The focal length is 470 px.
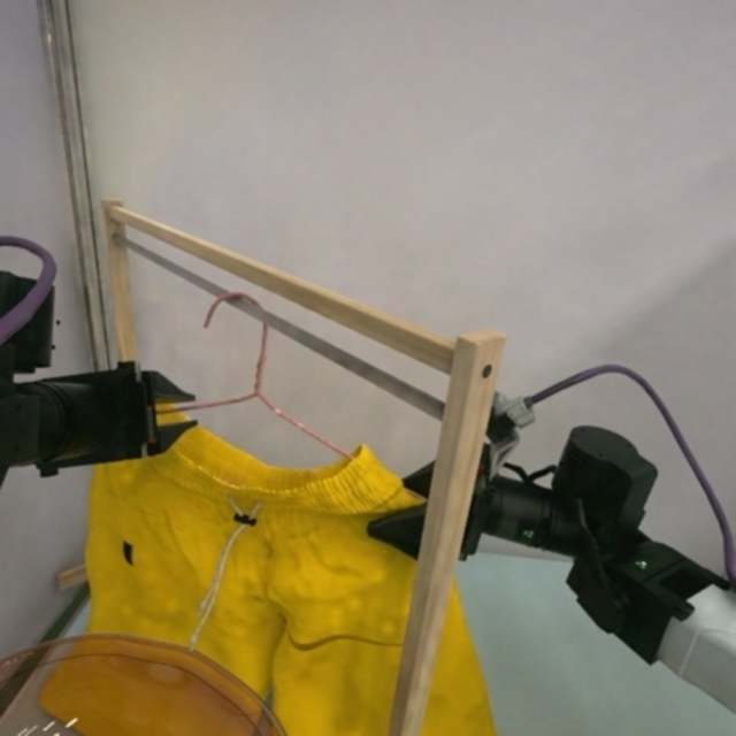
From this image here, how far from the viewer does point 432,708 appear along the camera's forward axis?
19.79 inches

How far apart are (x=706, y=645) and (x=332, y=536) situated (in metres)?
0.318

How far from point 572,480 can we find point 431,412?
0.216 m

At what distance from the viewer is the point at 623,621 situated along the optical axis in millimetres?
354

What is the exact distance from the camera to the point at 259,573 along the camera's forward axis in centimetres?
52.9

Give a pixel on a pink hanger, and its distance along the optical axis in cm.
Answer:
(257, 386), 44.3 cm

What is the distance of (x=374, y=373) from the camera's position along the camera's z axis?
28.2cm

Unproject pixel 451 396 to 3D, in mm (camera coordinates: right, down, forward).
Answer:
(41, 14, 230)

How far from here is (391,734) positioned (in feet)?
1.081

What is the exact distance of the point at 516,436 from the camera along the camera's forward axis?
1.325 feet

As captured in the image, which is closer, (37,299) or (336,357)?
(37,299)

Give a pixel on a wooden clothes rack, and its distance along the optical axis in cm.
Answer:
(452, 492), 24.6 cm

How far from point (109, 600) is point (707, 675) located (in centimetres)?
62.9

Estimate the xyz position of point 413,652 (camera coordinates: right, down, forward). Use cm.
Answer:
(2.8, 17.6, 29.2)

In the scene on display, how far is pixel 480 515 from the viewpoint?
1.368ft

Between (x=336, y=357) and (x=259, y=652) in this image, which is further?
(x=259, y=652)

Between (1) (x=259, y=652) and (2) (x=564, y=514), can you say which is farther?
(1) (x=259, y=652)

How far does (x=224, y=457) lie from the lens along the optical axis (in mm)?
551

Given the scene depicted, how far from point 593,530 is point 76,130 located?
772 mm
